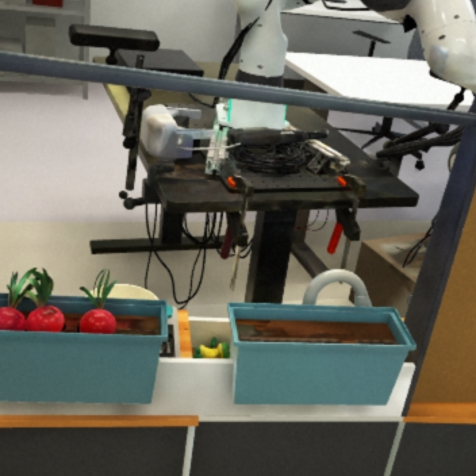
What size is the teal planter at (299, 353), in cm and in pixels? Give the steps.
Actual size ≈ 25.1 cm
Edges: (229, 352), (406, 355)
Apparent size = sqrt((406 - 229)^2 + (355 - 352)^2) = 177 px
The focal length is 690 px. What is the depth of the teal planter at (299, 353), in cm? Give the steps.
Depth = focal length * actual size / apparent size = 690 * 25.1 / 177 = 97.8 cm
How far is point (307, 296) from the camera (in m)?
1.04
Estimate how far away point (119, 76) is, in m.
0.80
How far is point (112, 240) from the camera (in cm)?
264.0
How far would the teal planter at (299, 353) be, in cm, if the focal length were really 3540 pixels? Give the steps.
Depth = focal length * actual size / apparent size = 3540 * 25.1 / 177 = 502.0 cm
